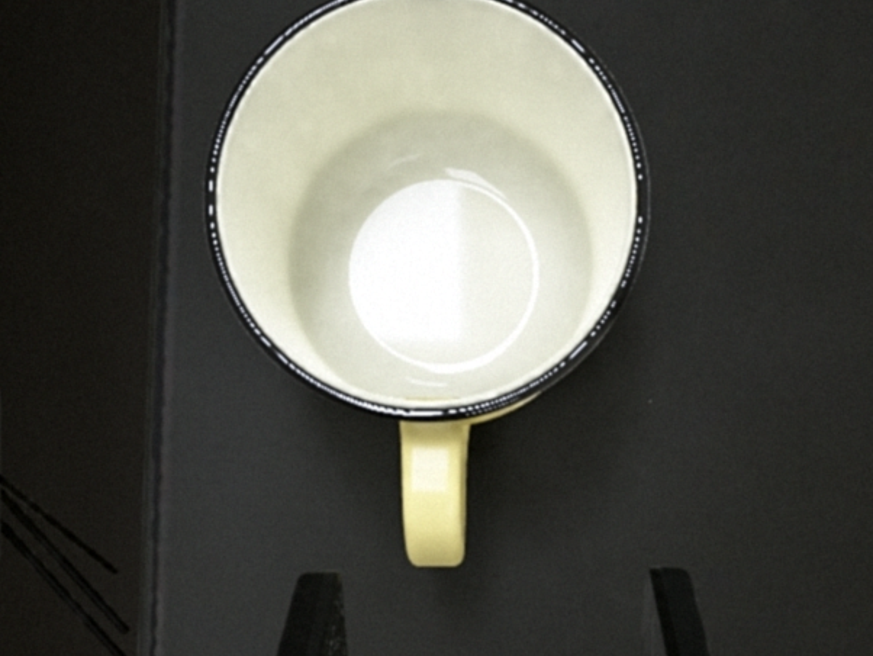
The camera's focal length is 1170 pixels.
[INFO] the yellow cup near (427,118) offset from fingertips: Left: 1.9 cm, up: 3.9 cm, forward: 17.8 cm
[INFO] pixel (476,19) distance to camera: 25.7 cm
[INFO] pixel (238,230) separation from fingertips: 12.3 cm
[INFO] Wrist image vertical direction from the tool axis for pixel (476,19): Up
